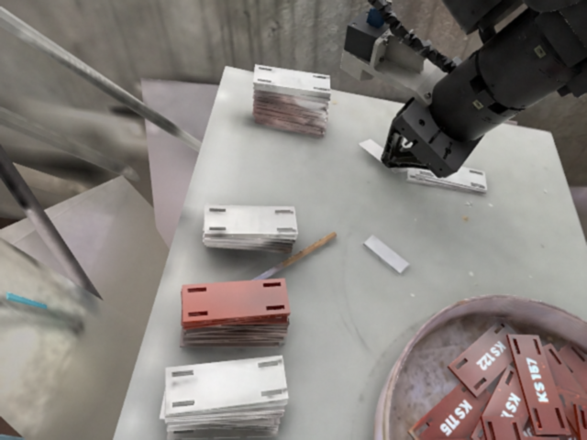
nearer to lens (the small flat strip at <375, 151> / the pink round bowl at <445, 335>)	The pink round bowl
range to pixel <455, 330>	15.0 in
viewer distance to pixel <187, 368>	11.6 in
nearer to lens (pixel <170, 379> / pixel <454, 84>)	Pixel <170, 379>
pixel <465, 324> z-depth	15.2 in
